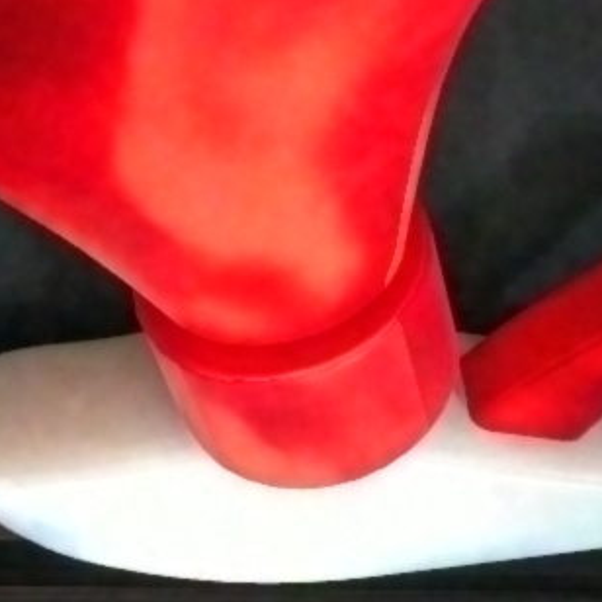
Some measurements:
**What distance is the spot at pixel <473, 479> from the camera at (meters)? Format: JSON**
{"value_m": 0.195}

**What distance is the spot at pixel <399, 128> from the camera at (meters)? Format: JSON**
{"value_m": 0.150}

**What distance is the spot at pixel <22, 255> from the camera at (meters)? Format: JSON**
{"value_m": 0.201}

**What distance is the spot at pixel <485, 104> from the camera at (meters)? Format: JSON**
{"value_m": 0.189}

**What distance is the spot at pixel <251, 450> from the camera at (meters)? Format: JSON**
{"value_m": 0.181}

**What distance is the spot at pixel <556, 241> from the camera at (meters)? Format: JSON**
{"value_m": 0.206}

